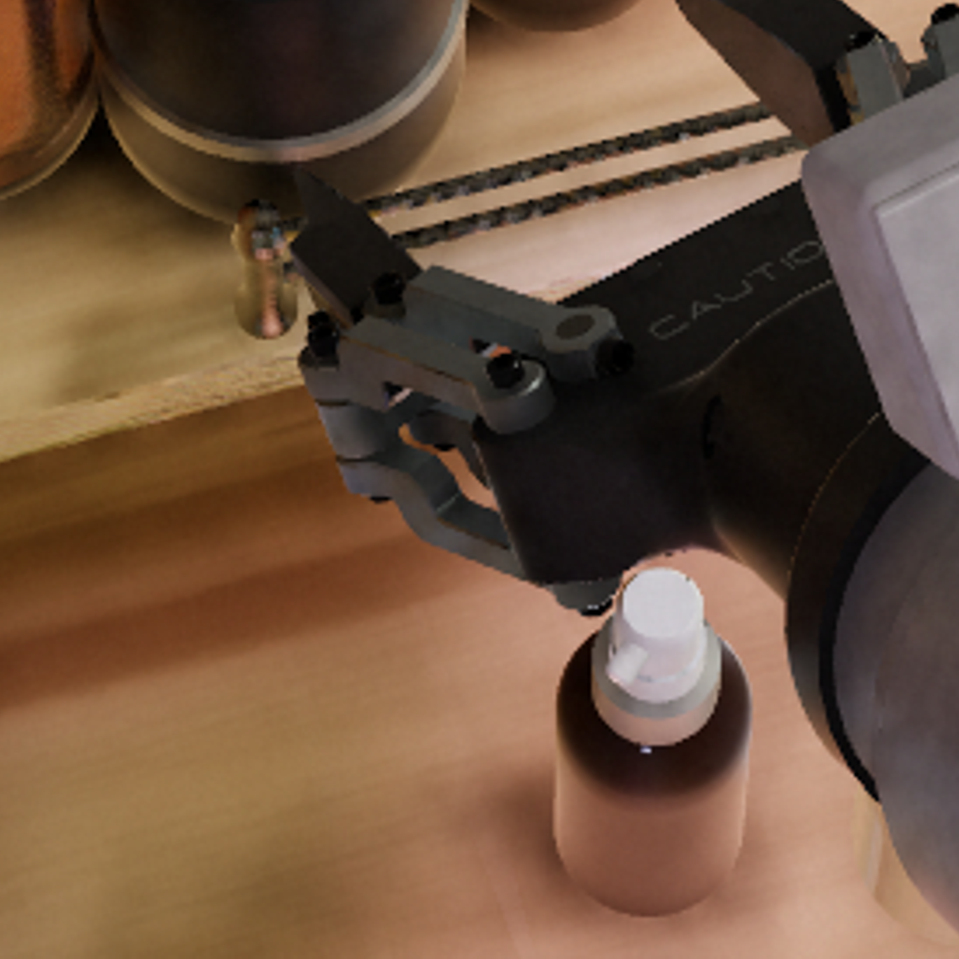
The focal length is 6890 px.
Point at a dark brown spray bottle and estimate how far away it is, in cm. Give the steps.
Position in the image: (635, 820)
Edge pixels: (557, 773), (748, 773)
Apparent size = 748 - 557 = 191 px
Real size ≈ 3.3 cm
Distance from the camera = focal length × real size / apparent size = 6890 × 3.3 / 191 = 119.0 cm
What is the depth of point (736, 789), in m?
1.19
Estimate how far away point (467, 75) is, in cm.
118.8
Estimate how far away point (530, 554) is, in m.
0.96
